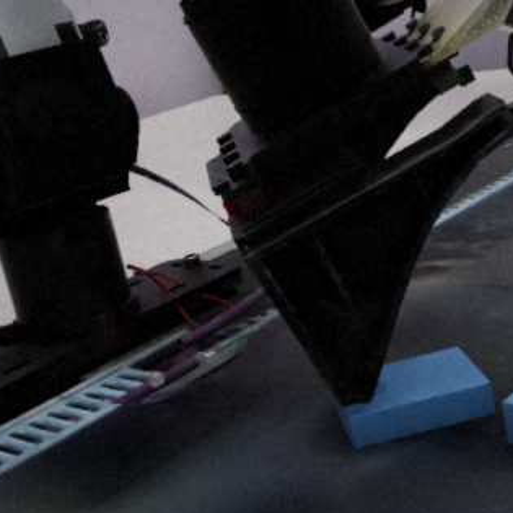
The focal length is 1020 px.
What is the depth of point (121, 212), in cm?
91.5
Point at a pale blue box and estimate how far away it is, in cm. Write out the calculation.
Pixel: (450, 396)
Opposite edges: (338, 414), (484, 377)
Size in pixels = √((484 - 338)² + (414 - 377)²) = 151 px
True size ≈ 5.8 cm
Distance from the camera = focal length · true size / size in pixels = 1020 · 5.8 / 151 = 39.2 cm
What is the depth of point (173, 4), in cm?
163.0
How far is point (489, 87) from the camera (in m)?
1.159
